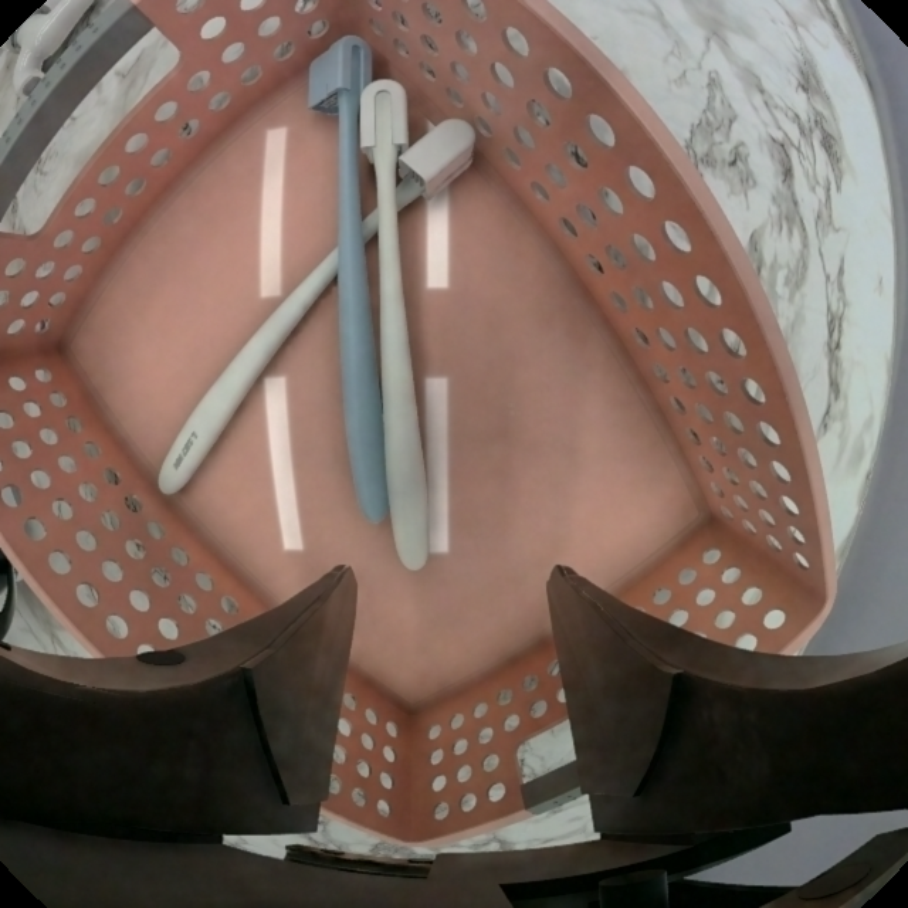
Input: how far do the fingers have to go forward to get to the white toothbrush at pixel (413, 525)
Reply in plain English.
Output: Roughly 3.2 cm.
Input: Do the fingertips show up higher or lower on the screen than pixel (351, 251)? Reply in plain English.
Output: The fingertips are lower in the photo.
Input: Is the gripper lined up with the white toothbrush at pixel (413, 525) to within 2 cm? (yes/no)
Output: no
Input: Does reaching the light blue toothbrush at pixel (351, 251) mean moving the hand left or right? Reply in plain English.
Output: Pretty sure it's left.
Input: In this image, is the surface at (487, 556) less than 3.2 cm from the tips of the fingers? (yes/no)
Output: no
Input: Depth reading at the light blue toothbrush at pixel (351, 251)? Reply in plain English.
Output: 12.3 cm, roughly.
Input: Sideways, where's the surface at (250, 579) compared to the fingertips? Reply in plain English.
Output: 9.4 cm left, more or less.
